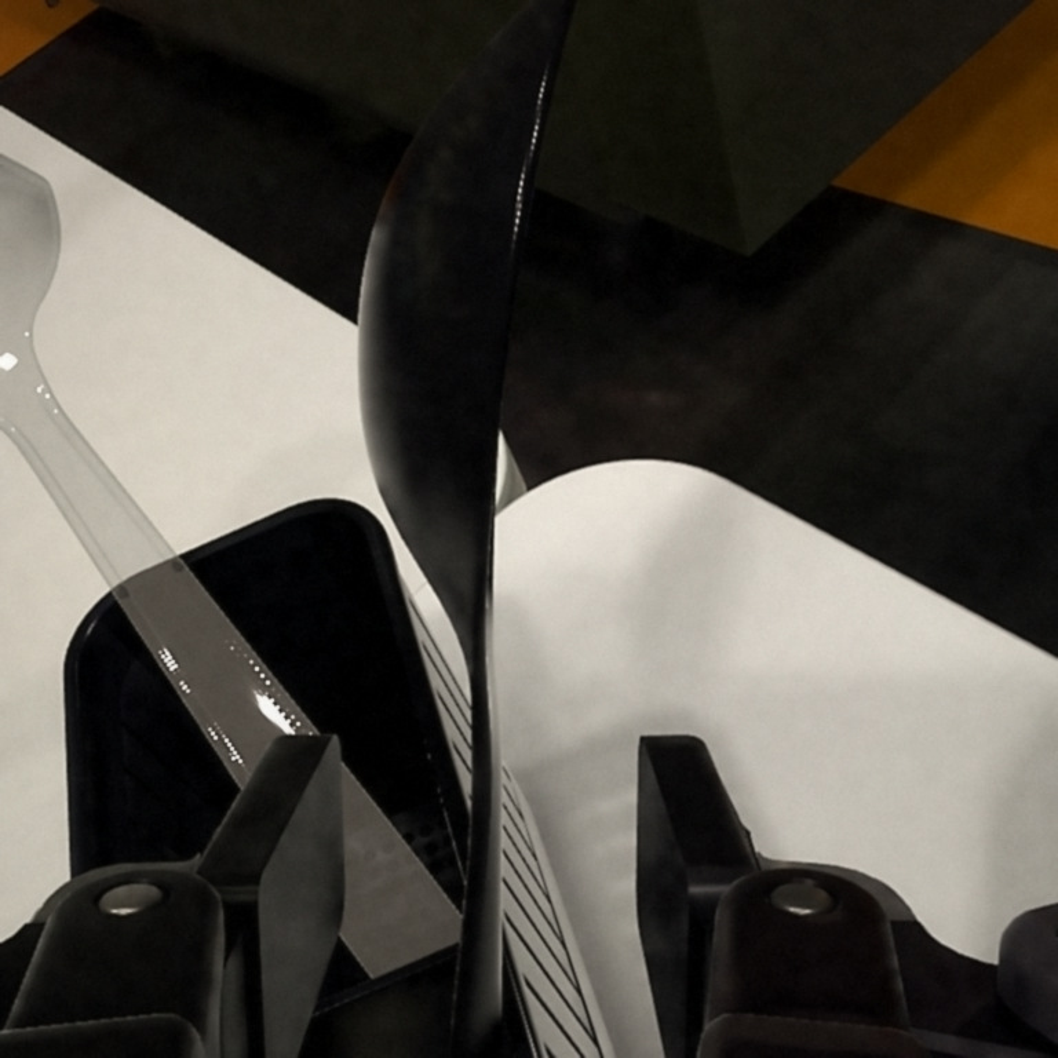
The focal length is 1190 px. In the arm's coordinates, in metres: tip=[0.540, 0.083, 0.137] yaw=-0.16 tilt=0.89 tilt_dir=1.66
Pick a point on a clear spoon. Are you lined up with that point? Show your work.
Clear spoon: at (243, 707)
Where the gripper would land if it went straight down: below the image
Offset right in the image: about -0.064 m
Offset up in the image: about 0.052 m
Image right, in the arm's axes = (cos(yaw), sin(yaw)) = (cos(-0.16), sin(-0.16)) = (0.987, -0.159)
Image up, in the arm's axes = (-sin(yaw), cos(yaw)) = (0.159, 0.987)
Move = offset right * image right + offset up * image up = -0.064 * (0.987, -0.159) + 0.052 * (0.159, 0.987) = (-0.055, 0.061) m
Target = tip + move = (0.540, 0.083) + (-0.055, 0.061) = (0.485, 0.144) m
Length of the move = sqrt((-0.055)^2 + 0.061^2) = 0.082 m
Lined up (within 0.02 m)? 0.082 >= 0.02, so no
